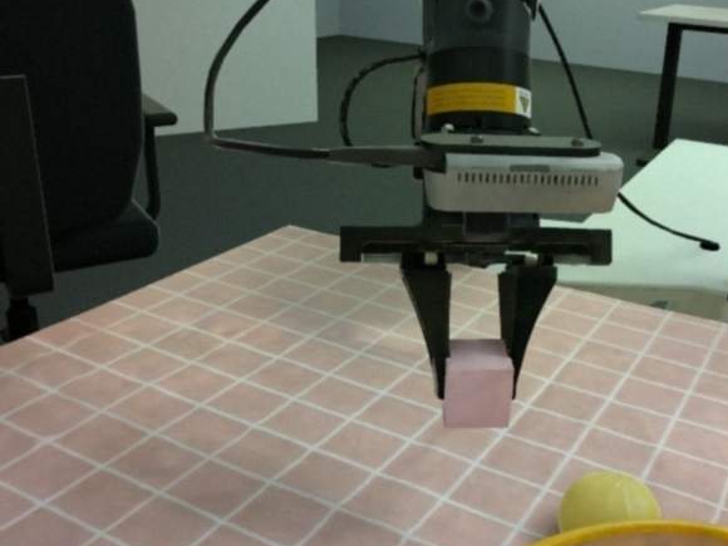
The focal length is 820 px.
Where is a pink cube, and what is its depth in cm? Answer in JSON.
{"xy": [480, 396], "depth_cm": 41.2}
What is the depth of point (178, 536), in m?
0.436
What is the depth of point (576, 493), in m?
0.437
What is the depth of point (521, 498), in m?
0.479
